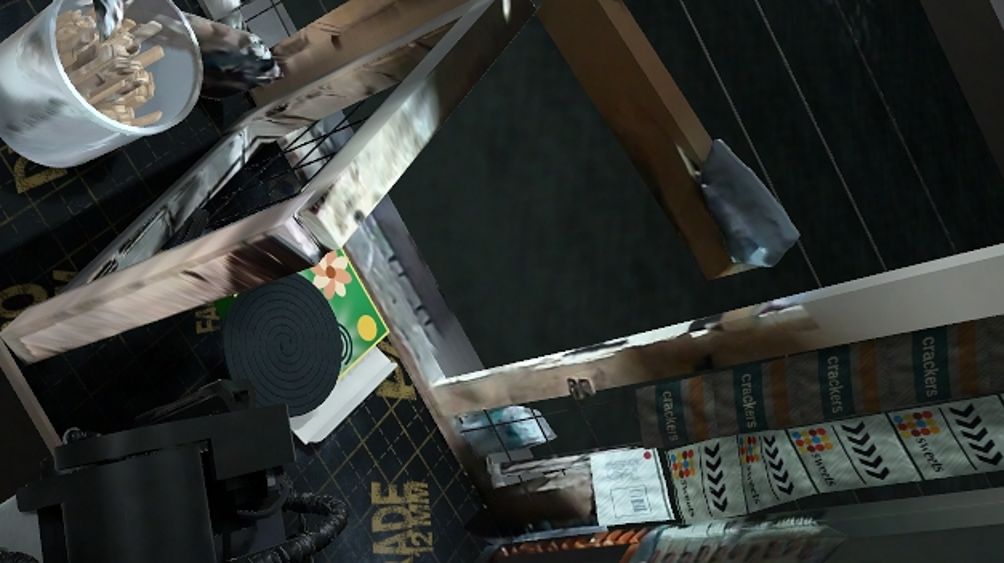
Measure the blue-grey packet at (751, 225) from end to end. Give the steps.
True span ≈ 9.0 cm
Edge pixels: (703, 167), (779, 260)
Apparent span = √((779 - 703)² + (260 - 167)²) = 120 px
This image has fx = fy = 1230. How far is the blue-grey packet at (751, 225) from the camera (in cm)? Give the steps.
Distance from the camera = focal length · true span / apparent span = 1230 · 9.0 / 120 = 92.2 cm
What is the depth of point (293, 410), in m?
1.06
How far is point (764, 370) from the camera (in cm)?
95.6
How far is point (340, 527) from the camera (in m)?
0.56
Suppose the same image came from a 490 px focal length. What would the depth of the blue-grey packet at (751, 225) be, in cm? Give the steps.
Distance from the camera = focal length · true span / apparent span = 490 · 9.0 / 120 = 36.8 cm
